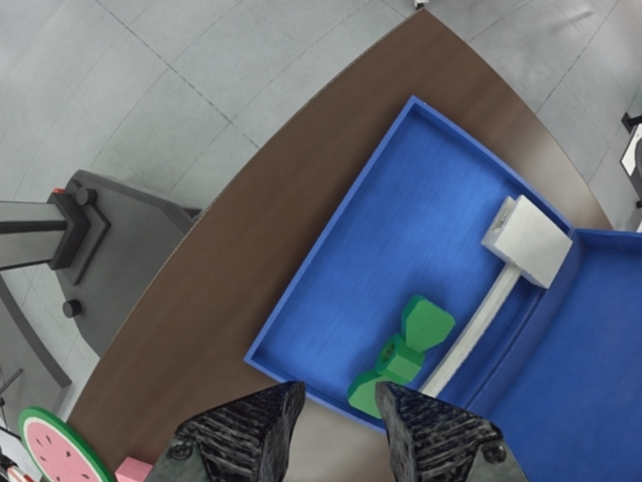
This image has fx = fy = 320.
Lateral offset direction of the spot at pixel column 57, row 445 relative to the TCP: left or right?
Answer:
Left
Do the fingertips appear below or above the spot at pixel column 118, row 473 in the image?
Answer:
Above
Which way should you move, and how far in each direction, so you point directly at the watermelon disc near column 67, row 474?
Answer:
26.4 centimetres left, 17.3 centimetres down
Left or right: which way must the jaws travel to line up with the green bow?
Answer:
Right
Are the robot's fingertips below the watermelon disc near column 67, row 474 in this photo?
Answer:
No
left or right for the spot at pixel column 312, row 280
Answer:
Left
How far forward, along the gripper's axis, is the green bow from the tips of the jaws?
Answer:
Approximately 3.8 centimetres
